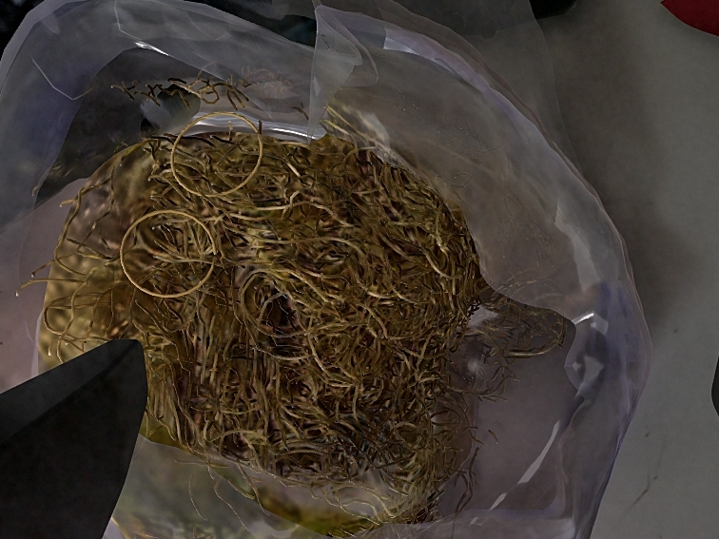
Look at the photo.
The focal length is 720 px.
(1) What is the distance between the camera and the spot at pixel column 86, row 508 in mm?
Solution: 89
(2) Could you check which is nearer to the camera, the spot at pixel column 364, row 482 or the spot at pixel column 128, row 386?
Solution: spot at pixel column 128, row 386
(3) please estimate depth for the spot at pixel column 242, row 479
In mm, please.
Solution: 238
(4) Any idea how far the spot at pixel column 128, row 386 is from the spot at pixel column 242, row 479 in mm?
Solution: 147
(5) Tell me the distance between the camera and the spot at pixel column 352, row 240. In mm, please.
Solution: 236
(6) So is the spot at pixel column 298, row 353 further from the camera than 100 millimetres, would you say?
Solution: Yes.
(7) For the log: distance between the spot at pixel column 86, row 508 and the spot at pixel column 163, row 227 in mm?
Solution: 156
